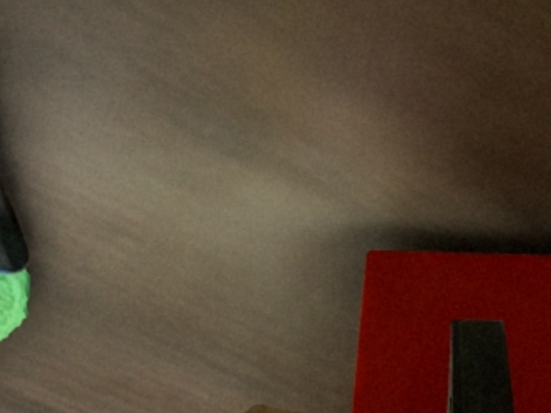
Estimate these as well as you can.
The camera depth at the surface at 58,29 is 207 millimeters.
As far as I can tell, the surface at 39,161 is 229 millimeters from the camera.
The camera sees the surface at 387,325 at a depth of 207 millimeters.
The distance between the lens and the surface at 73,103 is 218 millimeters.
